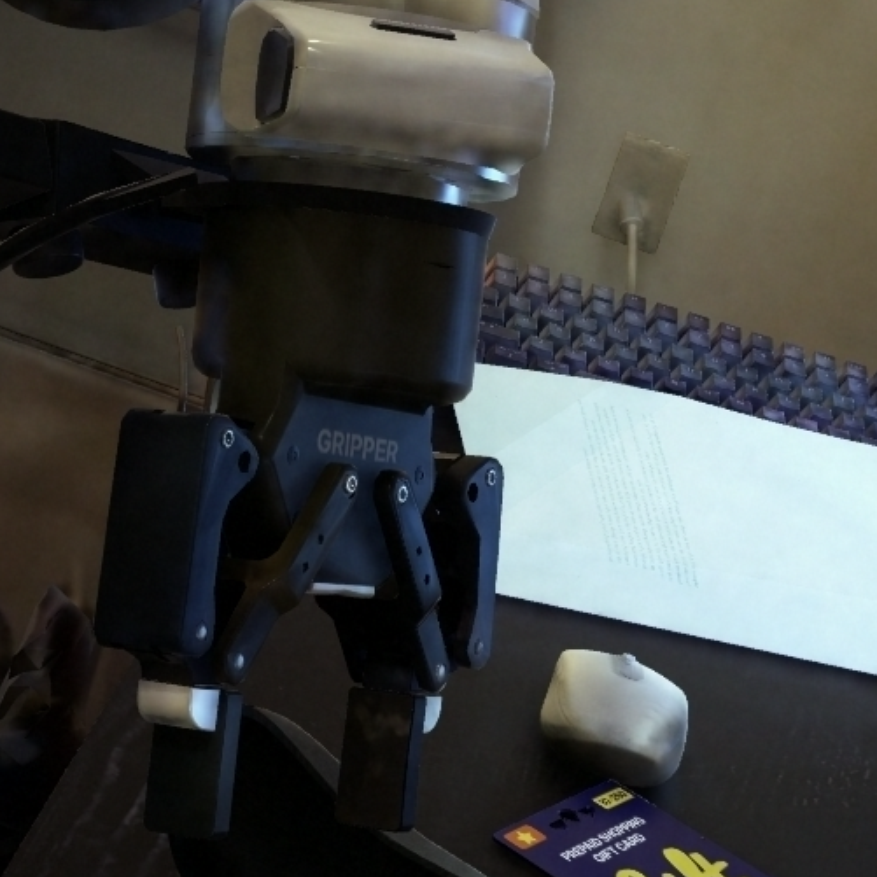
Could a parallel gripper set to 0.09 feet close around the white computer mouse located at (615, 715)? no
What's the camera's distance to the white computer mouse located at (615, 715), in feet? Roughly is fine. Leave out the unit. 4
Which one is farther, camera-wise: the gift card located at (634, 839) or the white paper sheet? white paper sheet
